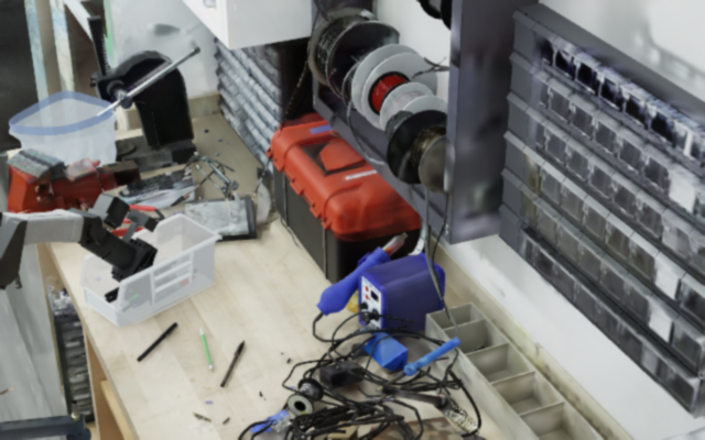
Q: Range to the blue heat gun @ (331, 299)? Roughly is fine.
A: Around 2.5 m
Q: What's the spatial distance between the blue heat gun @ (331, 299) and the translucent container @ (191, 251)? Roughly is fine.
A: Around 0.3 m
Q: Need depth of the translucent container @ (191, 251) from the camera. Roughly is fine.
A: Around 2.6 m
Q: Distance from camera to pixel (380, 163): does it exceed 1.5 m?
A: Yes
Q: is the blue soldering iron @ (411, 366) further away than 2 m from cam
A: Yes
